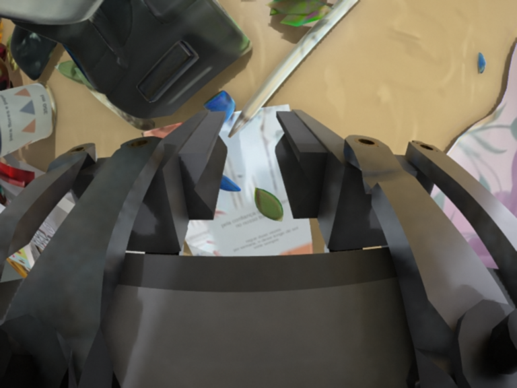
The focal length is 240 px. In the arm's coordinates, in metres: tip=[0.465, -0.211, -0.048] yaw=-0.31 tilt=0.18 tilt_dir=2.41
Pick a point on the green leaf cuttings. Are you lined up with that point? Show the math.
Green leaf cuttings: pixel (303, 13)
Going straight down, the gripper lands at: (260, 120)
Error right in the image: about 0.024 m
Error up in the image: about 0.065 m
Image right, in the arm's axes = (cos(yaw), sin(yaw)) = (cos(-0.31), sin(-0.31)) = (0.952, -0.305)
Image up, in the arm's axes = (-sin(yaw), cos(yaw)) = (0.305, 0.952)
Move = error right * image right + error up * image up = 0.024 * (0.952, -0.305) + 0.065 * (0.305, 0.952) = (0.043, 0.055) m
Target = tip + move = (0.465, -0.211) + (0.043, 0.055) = (0.508, -0.156) m
Distance to move = sqrt(0.043^2 + 0.055^2) = 0.070 m
Lined up (within 0.02 m)? 0.070 >= 0.02, so no
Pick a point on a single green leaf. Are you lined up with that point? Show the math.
Single green leaf: pixel (263, 205)
Going straight down, the gripper lands at: (260, 120)
Error right in the image: about 0.002 m
Error up in the image: about -0.059 m
Image right, in the arm's axes = (cos(yaw), sin(yaw)) = (cos(-0.31), sin(-0.31)) = (0.952, -0.305)
Image up, in the arm's axes = (-sin(yaw), cos(yaw)) = (0.305, 0.952)
Move = error right * image right + error up * image up = 0.002 * (0.952, -0.305) + (-0.059) * (0.305, 0.952) = (-0.016, -0.057) m
Target = tip + move = (0.465, -0.211) + (-0.016, -0.057) = (0.449, -0.268) m
Distance to move = sqrt((-0.016)^2 + (-0.057)^2) = 0.059 m
Lined up (within 0.02 m)? 0.059 >= 0.02, so no
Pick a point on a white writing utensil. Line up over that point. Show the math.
White writing utensil: pixel (344, 5)
Going straight down, the gripper lands at: (260, 120)
Error right in the image: about 0.048 m
Error up in the image: about 0.076 m
Image right, in the arm's axes = (cos(yaw), sin(yaw)) = (cos(-0.31), sin(-0.31)) = (0.952, -0.305)
Image up, in the arm's axes = (-sin(yaw), cos(yaw)) = (0.305, 0.952)
Move = error right * image right + error up * image up = 0.048 * (0.952, -0.305) + 0.076 * (0.305, 0.952) = (0.069, 0.058) m
Target = tip + move = (0.465, -0.211) + (0.069, 0.058) = (0.534, -0.153) m
Distance to move = sqrt(0.069^2 + 0.058^2) = 0.090 m
Lined up before moving (within 0.02 m)? 0.090 >= 0.02, so no
